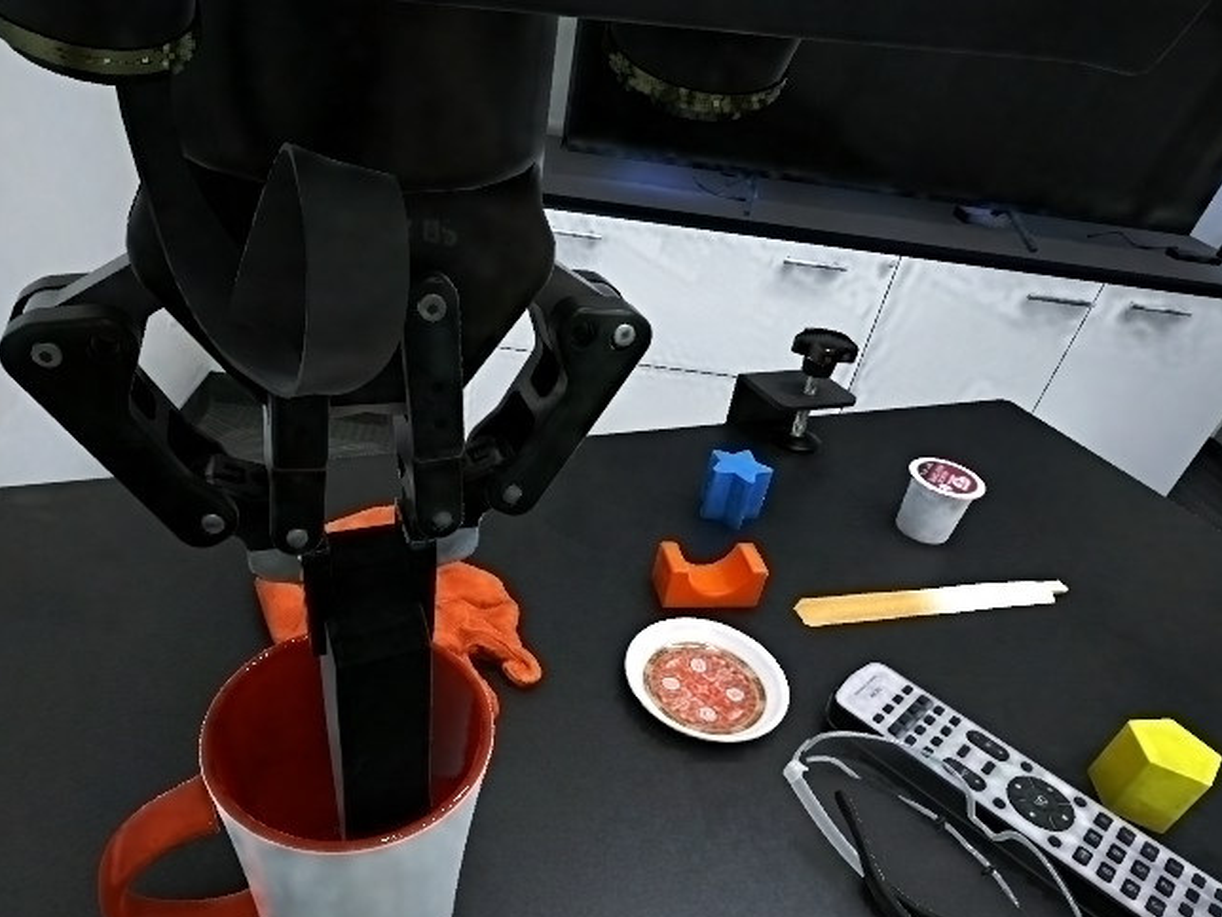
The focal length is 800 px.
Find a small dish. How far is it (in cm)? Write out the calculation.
Position in the image: (735, 703)
Opposite edges: (632, 643), (781, 717)
Apparent span = √((781 - 632)² + (717 - 643)²) = 166 px
True span ≈ 8.5 cm
Distance = focal length × true span / apparent span = 800 × 8.5 / 166 = 41.0 cm
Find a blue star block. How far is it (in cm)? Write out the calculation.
Position in the image: (731, 490)
Opposite edges: (723, 520), (746, 450)
Apparent span = √((746 - 723)² + (520 - 450)²) = 74 px
True span ≈ 5.3 cm
Distance = focal length × true span / apparent span = 800 × 5.3 / 74 = 57.3 cm
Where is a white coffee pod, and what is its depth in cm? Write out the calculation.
Position in the image: (930, 498)
Opposite edges: (930, 544), (950, 463)
Apparent span = √((950 - 930)² + (544 - 463)²) = 83 px
True span ≈ 6.0 cm
Distance = focal length × true span / apparent span = 800 × 6.0 / 83 = 57.8 cm
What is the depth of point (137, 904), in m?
0.266
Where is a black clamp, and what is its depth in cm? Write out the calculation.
Position in the image: (769, 388)
Opposite edges: (771, 442), (826, 328)
Apparent span = √((826 - 771)² + (442 - 328)²) = 127 px
True span ≈ 9.7 cm
Distance = focal length × true span / apparent span = 800 × 9.7 / 127 = 61.1 cm
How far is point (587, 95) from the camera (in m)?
1.669
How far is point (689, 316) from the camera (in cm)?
182.0
